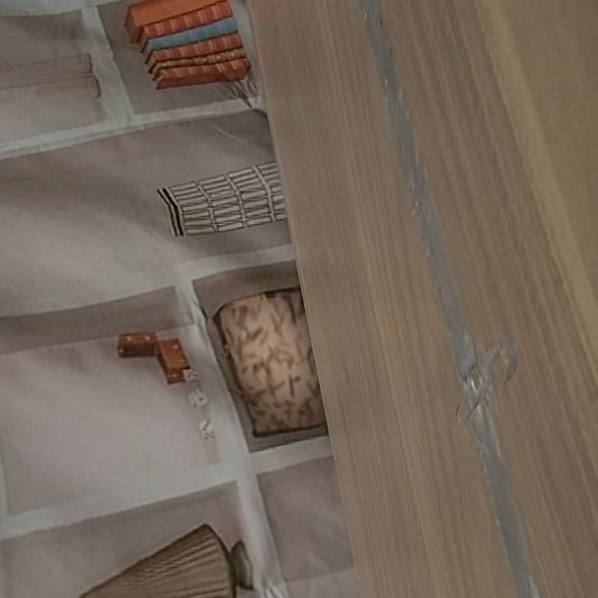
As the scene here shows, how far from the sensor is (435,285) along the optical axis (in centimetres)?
27.7

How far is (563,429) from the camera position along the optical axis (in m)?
0.19

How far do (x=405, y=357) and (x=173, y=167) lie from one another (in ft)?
1.25

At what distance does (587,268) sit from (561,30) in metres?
0.07

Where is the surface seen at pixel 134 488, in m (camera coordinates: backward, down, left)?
(-0.472, 0.161, 0.139)

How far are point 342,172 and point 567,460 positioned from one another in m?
0.25

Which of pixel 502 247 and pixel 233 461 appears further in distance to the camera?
pixel 233 461

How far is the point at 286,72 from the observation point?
520 millimetres

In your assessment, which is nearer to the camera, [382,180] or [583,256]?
[583,256]

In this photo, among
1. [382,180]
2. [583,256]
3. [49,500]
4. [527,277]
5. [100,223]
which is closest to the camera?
[583,256]

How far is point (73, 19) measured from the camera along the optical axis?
0.68 metres

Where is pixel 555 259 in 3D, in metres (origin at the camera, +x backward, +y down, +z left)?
(-0.193, -0.012, -0.082)

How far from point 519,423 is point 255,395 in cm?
32.1

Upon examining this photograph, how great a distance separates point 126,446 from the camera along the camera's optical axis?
481mm

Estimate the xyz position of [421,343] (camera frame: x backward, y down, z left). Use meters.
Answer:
(-0.296, 0.024, -0.062)

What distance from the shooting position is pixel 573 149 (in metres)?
0.18

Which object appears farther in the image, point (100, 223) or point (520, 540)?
point (100, 223)

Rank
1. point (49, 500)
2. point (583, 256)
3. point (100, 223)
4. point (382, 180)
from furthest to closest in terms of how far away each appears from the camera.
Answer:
1. point (100, 223)
2. point (49, 500)
3. point (382, 180)
4. point (583, 256)

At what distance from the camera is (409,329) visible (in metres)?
0.31

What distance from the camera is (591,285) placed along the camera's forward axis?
0.581ft

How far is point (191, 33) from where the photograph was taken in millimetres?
691

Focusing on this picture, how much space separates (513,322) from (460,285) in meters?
0.04

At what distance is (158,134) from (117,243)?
13.3 cm
